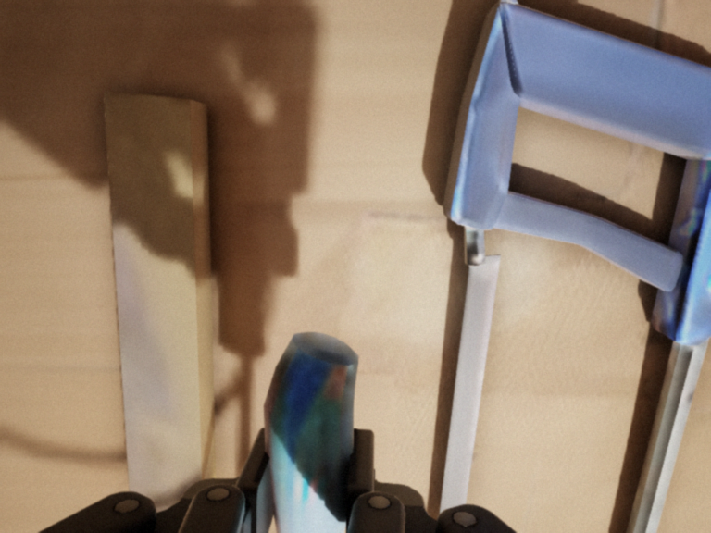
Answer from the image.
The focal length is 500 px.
Question: Camera-to-long tan bar @ (179,364) range? Measure in cm. Format: JSON
Answer: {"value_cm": 20.8}

Question: I want to know how far the hacksaw @ (510,38) is from the long tan bar @ (179,364). Measure in cm. Format: JSON
Answer: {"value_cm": 17.8}

Question: Work out how far the hacksaw @ (510,38) is from the camera's viewpoint. Measure in cm. Format: JSON
Answer: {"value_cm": 17.3}

